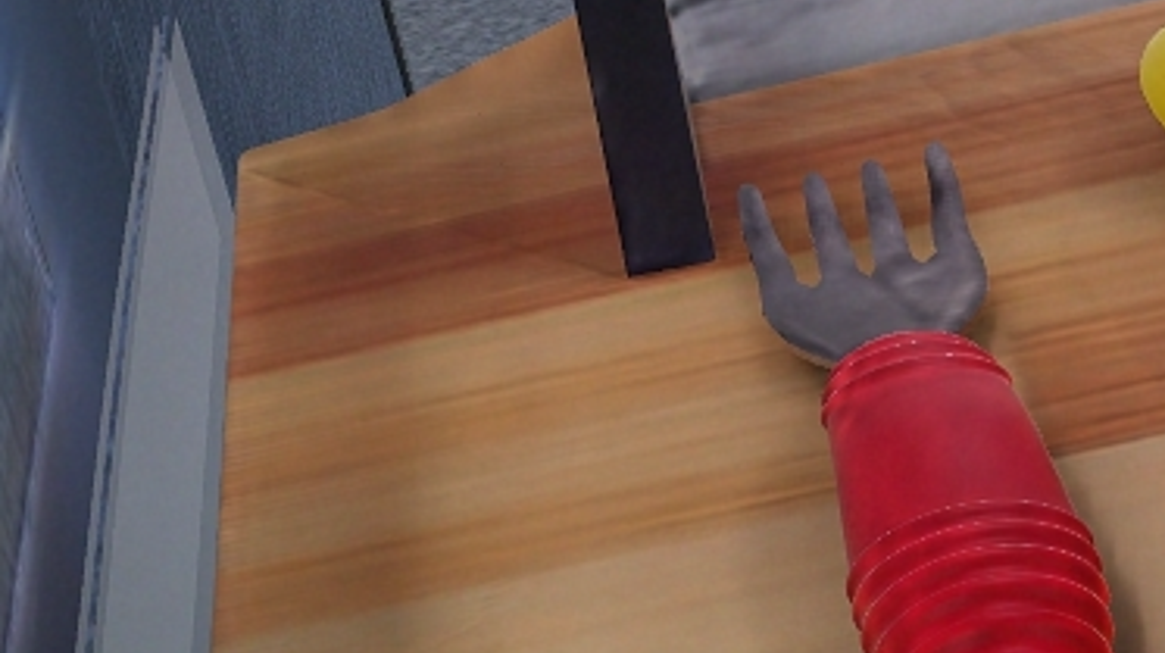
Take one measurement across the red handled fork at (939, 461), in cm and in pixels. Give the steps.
True size ≈ 2.1 cm
Edges: (837, 492), (1039, 433)
Apparent size = √((1039 - 837)² + (492 - 433)²) = 210 px
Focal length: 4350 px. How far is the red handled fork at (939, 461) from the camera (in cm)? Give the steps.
Depth = focal length · true size / apparent size = 4350 · 2.1 / 210 = 43.5 cm
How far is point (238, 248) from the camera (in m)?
0.54
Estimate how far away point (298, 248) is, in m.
0.54
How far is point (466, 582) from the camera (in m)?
0.46
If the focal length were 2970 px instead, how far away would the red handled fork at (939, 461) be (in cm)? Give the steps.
Depth = focal length · true size / apparent size = 2970 · 2.1 / 210 = 29.7 cm
